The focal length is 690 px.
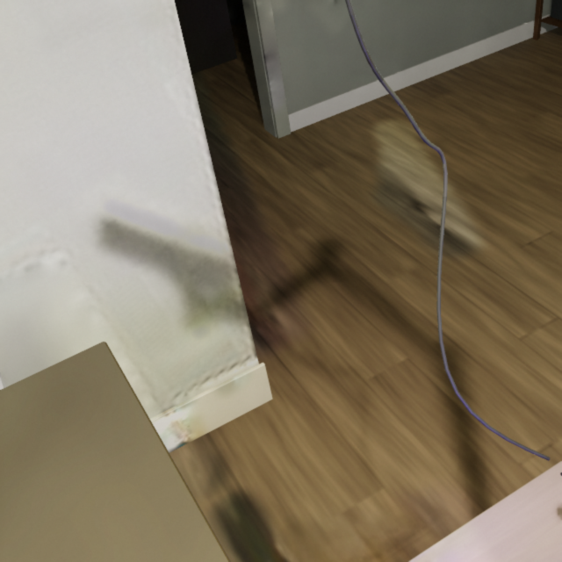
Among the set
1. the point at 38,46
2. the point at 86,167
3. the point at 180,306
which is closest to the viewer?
the point at 38,46

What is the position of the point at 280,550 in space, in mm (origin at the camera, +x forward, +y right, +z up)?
(1622, -1, -629)

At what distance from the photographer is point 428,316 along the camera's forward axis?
2.150 m

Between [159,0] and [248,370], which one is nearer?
[159,0]

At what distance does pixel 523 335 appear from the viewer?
2.034 m

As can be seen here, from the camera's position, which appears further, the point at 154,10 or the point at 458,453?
the point at 458,453

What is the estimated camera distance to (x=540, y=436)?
5.768 ft

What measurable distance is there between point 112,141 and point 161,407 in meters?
0.741

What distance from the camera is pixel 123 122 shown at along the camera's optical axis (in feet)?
4.448

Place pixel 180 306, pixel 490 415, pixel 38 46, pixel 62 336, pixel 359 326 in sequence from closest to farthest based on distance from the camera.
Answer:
pixel 38 46
pixel 62 336
pixel 180 306
pixel 490 415
pixel 359 326

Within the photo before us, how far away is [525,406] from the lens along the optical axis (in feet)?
6.030

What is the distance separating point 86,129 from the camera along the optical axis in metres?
1.327

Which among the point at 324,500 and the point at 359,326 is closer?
the point at 324,500

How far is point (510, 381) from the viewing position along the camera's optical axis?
1.908 m

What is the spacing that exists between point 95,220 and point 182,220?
0.640ft

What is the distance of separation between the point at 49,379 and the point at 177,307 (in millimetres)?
811

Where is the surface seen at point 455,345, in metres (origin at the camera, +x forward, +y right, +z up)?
(2.041, 0.513, -0.190)

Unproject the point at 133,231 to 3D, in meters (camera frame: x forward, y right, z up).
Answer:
(1.491, -0.318, 0.107)

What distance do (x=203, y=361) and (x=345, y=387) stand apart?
1.439 feet

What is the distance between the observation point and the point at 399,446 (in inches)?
70.72

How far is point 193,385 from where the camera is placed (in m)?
1.816

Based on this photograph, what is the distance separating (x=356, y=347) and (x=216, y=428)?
19.16 inches

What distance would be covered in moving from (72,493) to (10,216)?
0.778 meters
